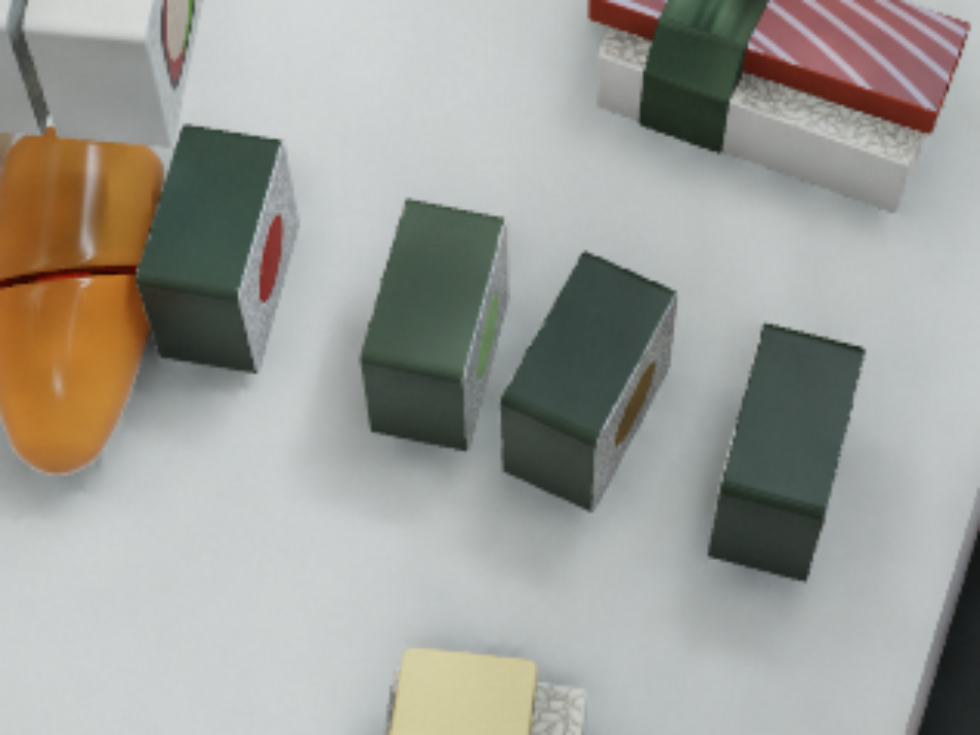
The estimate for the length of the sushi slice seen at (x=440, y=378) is 4.9 cm.
